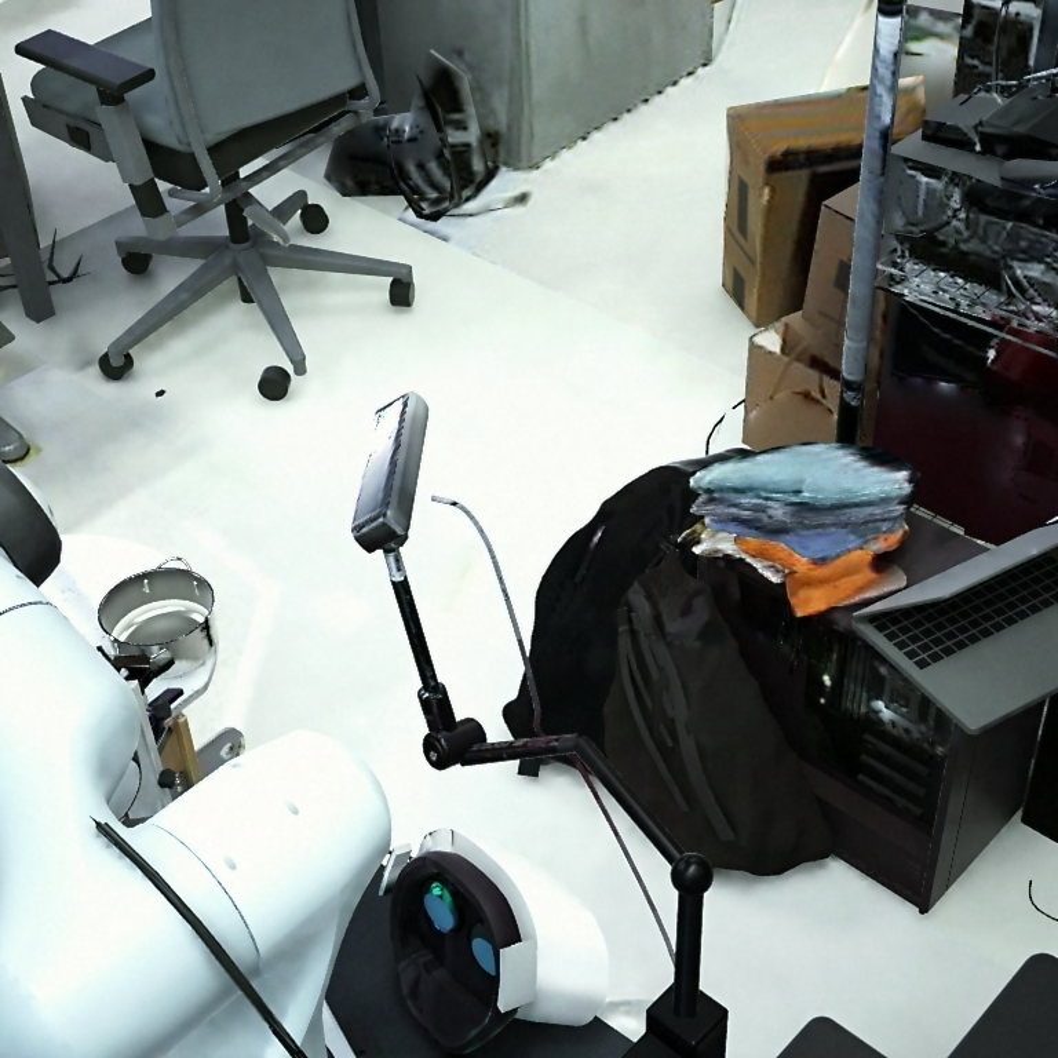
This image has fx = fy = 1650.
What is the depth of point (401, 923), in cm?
132.7
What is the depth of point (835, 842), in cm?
228.9
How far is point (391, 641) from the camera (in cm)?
268.1
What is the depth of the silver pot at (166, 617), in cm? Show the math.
Physical size ≈ 12.7 cm
Edge pixels: (109, 646), (214, 597)
Size in the image = √((214 - 109)² + (646 - 597)²) = 116 px
Distance from the camera = focal length · physical size / size in the image = 1650 · 12.7 / 116 = 180.6 cm
